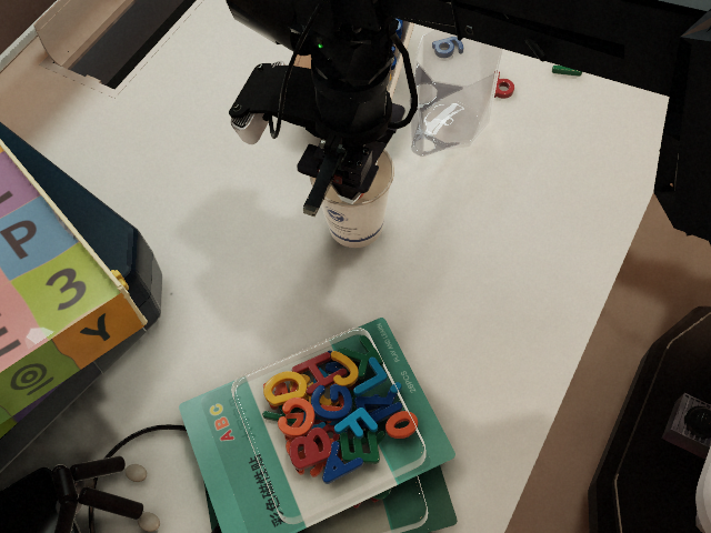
measured depth of the pack at pixel (271, 439)	23.2 in.
closest between point (288, 301) and the small tripod at pixel (70, 502)	The small tripod at pixel (70, 502).
foreground pick, point (209, 258) vs point (167, 51)	Point (209, 258).
point (10, 518)-to-point (188, 292) depth gap	4.1 in.
camera depth of point (363, 319)	26.9 in.
point (493, 419) camera depth	24.9 in.
